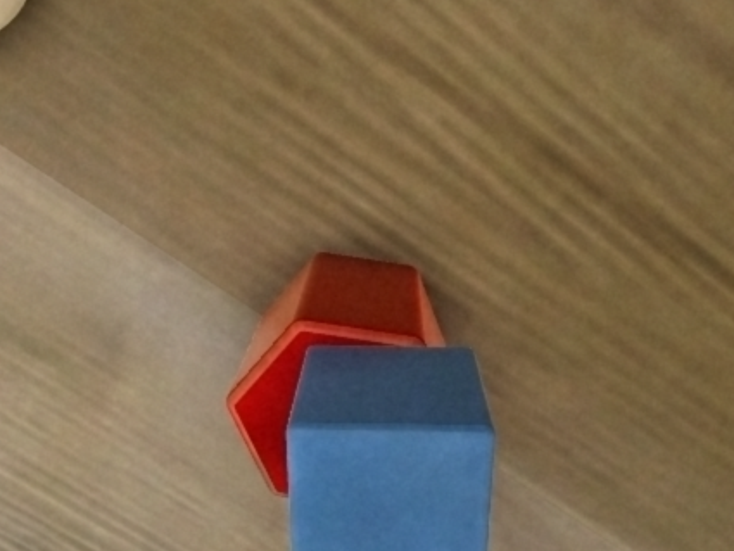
sensor-to-blue block near (384, 505) distance:
10.5 cm
Distance (the blue block near (384, 505), the red hexagonal block near (327, 299)):
4.4 cm
d(the spot at pixel (182, 439), the spot at pixel (4, 19)):
10.2 cm
farther object (the spot at pixel (467, 515) | the spot at pixel (612, 161)):
the spot at pixel (612, 161)
depth margin the spot at pixel (182, 439) over the spot at pixel (4, 19):
3.7 cm
lens-to-red hexagonal block near (327, 299) distance:
13.7 cm
camera depth of the spot at pixel (391, 101):
15.1 cm
Distance (the spot at pixel (532, 425), the spot at pixel (612, 161)):
6.6 cm
